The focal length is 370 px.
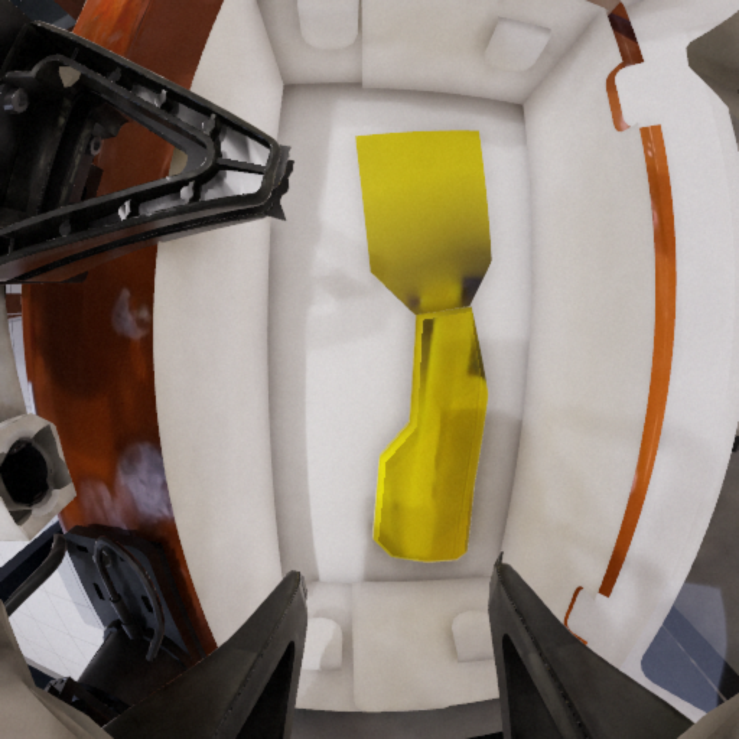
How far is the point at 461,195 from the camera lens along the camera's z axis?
14.6 cm

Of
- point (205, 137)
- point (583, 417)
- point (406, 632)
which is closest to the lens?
point (205, 137)

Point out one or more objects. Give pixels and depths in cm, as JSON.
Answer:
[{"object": "yellow spatula", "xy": [420, 224], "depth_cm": 14.8}]

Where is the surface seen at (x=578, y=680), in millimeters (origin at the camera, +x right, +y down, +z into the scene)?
(36, 53, 40)

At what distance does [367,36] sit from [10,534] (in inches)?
7.87

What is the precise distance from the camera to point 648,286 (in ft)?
0.26

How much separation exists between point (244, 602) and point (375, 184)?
0.18m

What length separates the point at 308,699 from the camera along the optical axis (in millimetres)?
101

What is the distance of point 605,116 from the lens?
8.4 centimetres

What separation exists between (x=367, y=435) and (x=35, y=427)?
131mm

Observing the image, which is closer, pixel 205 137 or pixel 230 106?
pixel 205 137

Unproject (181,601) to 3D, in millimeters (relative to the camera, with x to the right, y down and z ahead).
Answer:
(-120, 147, 183)

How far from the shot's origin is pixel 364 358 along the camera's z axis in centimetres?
15.9

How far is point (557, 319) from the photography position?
5.29 inches

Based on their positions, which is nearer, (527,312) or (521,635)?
(521,635)

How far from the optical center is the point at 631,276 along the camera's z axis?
3.45 inches

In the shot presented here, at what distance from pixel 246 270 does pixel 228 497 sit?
0.264ft

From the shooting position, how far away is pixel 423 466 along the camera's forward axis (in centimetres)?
15.8
